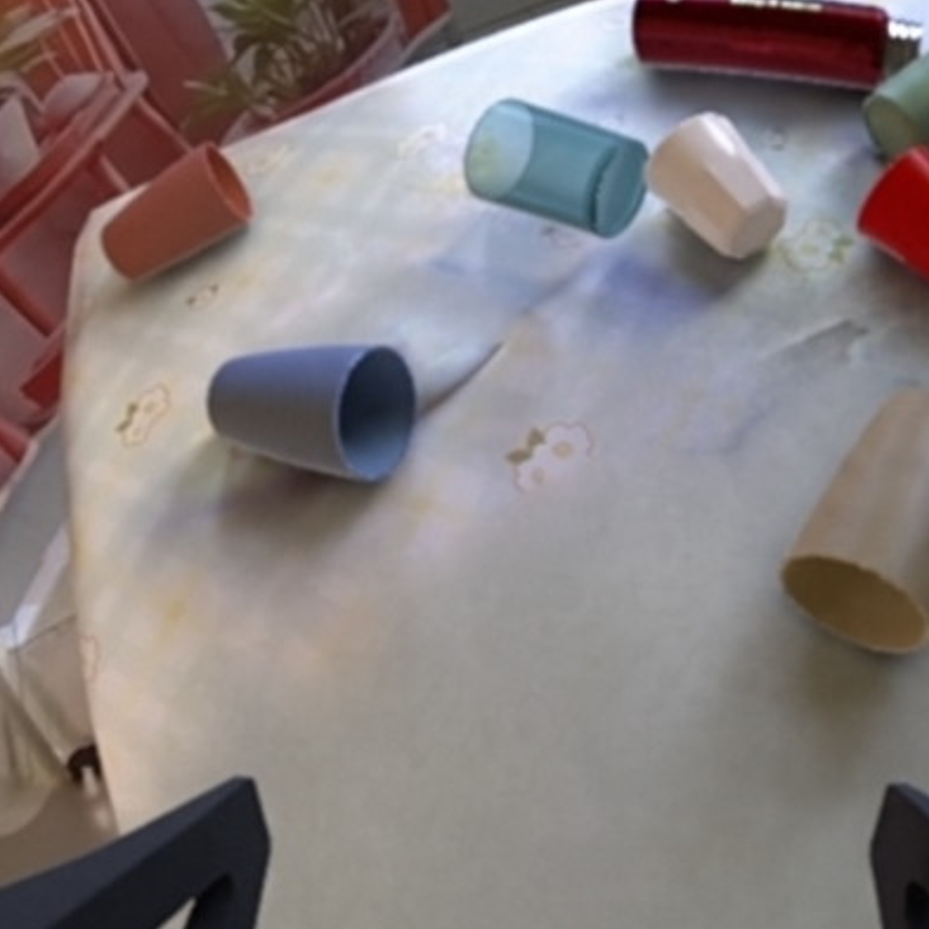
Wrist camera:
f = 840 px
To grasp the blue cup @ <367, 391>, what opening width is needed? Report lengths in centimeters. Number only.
6.4
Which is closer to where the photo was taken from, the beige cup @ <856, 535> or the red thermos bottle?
beige cup
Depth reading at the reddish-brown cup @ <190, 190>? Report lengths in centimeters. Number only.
50.4
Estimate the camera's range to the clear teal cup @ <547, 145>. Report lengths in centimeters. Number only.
43.4
